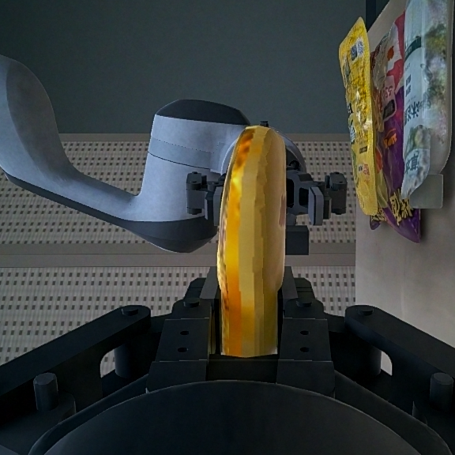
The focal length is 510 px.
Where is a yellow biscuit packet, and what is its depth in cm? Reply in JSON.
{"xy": [265, 182], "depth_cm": 15.3}
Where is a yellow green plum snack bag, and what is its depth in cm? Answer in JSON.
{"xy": [362, 159], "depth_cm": 64.8}
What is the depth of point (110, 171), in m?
1.480
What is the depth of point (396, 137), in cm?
60.9
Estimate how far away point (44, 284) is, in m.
1.258
